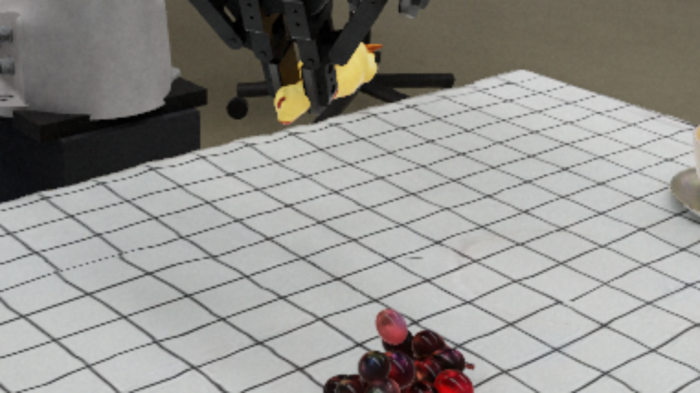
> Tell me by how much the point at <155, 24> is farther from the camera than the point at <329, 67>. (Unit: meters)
Around 0.388 metres, I think.
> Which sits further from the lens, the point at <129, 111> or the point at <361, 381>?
the point at <129, 111>
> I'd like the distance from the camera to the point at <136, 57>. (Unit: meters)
The depth is 1.081 metres.
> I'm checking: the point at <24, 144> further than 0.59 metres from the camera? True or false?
true
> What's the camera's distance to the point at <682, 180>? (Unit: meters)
0.996 metres from the camera.
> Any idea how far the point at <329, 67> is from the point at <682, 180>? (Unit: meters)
0.400 metres
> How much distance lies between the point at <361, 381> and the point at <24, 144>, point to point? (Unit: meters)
The distance is about 0.566 metres.
